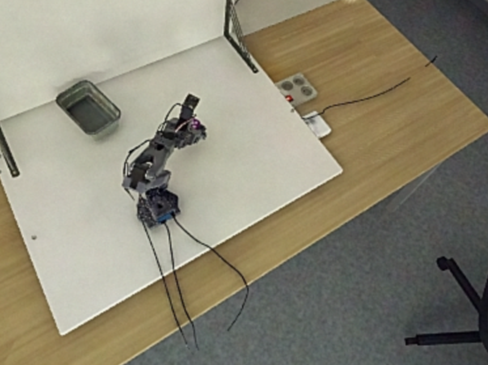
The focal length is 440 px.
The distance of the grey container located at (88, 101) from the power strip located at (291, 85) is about two feet.
